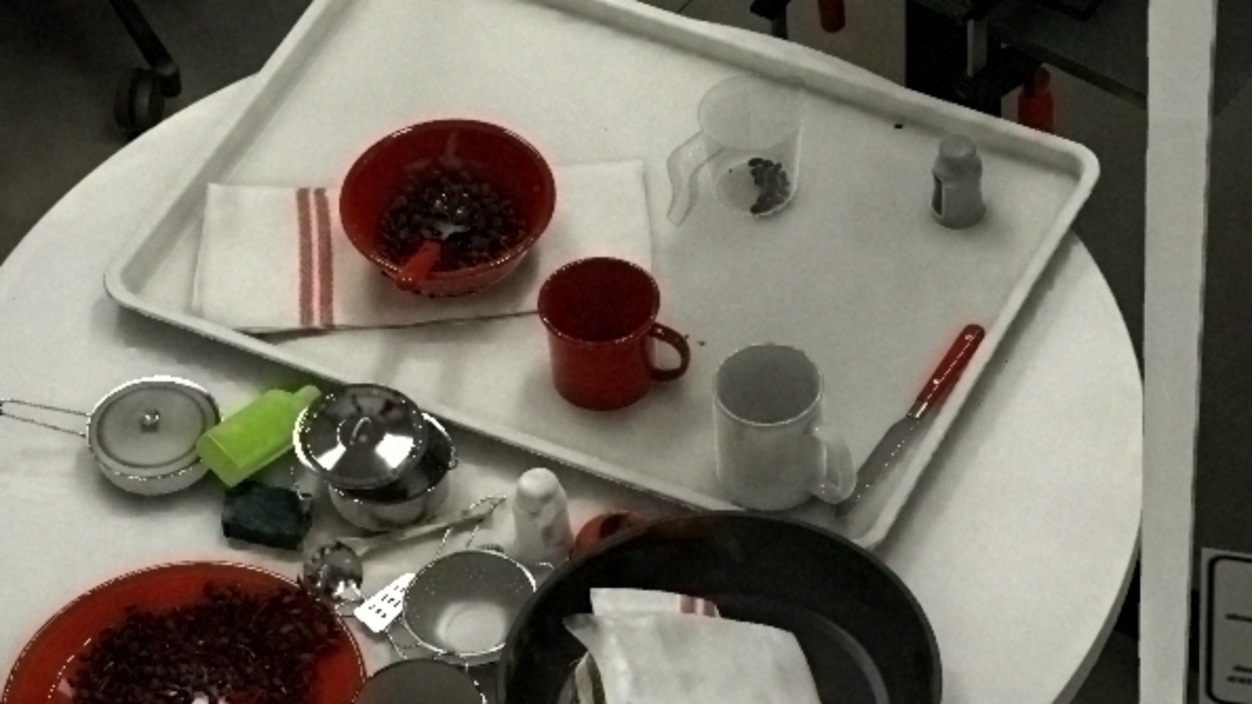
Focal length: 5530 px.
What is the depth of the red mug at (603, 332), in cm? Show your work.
Actual size ≈ 11.5 cm
Opposite edges: (567, 264), (639, 400)
Apparent size = √((639 − 567)² + (400 − 264)²) = 154 px
Depth = focal length × actual size / apparent size = 5530 × 11.5 / 154 = 413.0 cm
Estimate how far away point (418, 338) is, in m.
4.16
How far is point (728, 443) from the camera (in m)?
4.00
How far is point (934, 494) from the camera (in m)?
4.05
